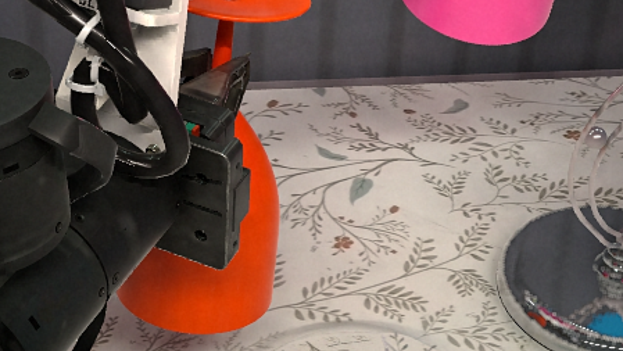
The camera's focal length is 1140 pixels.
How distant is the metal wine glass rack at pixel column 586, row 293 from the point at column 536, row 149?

about 0.185 m

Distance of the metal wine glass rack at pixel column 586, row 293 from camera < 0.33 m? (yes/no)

no

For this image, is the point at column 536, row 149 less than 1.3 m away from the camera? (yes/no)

yes

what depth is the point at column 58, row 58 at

about 0.896 m

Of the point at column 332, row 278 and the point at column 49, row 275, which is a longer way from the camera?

the point at column 332, row 278

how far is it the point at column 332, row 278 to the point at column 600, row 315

about 0.163 m

